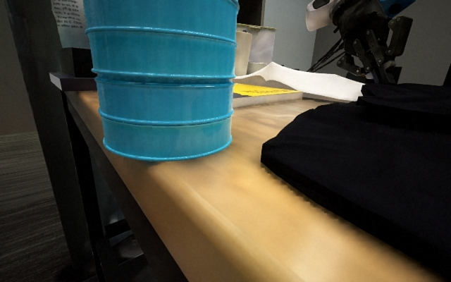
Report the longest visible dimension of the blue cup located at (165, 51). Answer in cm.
6.2 cm
